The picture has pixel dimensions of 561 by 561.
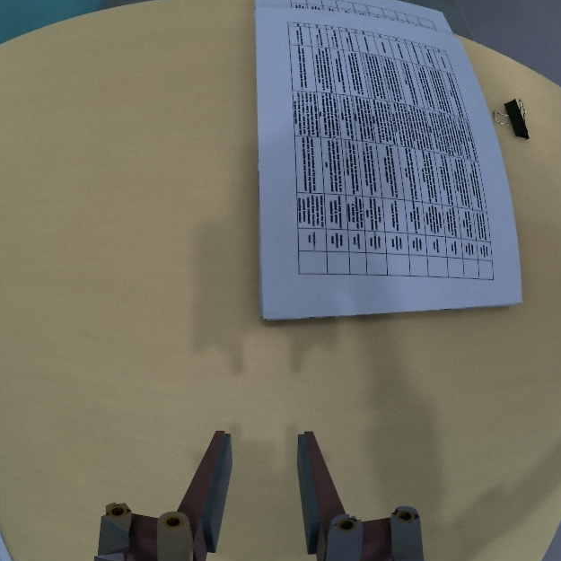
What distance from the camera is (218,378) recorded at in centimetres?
21.4

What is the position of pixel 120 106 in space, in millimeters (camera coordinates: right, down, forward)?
(-139, -154, 224)

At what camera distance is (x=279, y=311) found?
0.654 ft

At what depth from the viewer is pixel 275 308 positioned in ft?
0.65

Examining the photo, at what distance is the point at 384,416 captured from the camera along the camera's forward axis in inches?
8.63

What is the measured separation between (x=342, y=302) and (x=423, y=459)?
159 millimetres

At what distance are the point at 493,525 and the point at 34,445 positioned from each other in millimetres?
475

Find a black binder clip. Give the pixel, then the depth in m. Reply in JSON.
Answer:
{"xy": [510, 107], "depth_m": 0.244}

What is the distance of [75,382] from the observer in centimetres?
20.5

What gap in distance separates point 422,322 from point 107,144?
0.963 ft

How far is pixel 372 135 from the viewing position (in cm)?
21.2

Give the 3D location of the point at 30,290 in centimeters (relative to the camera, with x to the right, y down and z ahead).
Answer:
(-20.9, 0.7, 20.7)

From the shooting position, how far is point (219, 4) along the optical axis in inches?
9.41

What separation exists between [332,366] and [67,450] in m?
0.23

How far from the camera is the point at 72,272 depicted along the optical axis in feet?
0.69

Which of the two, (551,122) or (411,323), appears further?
(551,122)

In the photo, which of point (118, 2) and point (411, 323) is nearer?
point (411, 323)

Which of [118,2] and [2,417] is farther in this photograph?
[118,2]
